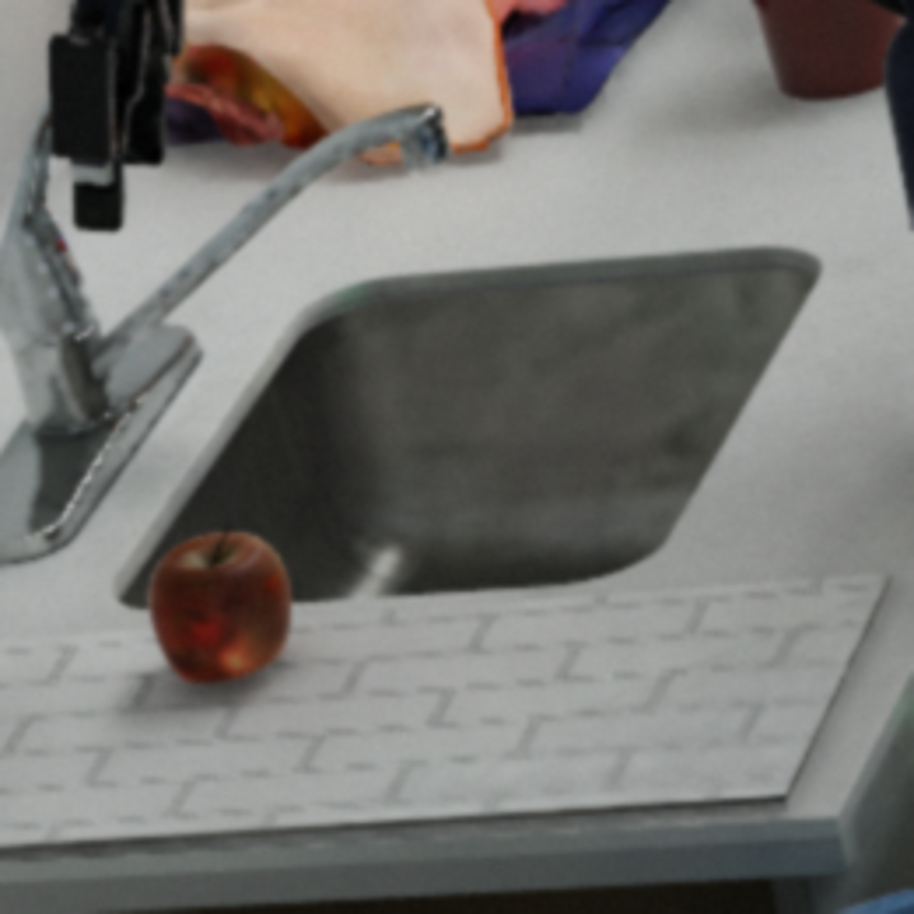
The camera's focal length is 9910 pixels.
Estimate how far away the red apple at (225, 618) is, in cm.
454.8
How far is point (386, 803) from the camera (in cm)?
423.8
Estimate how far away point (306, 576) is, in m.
4.82
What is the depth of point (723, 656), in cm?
430.3
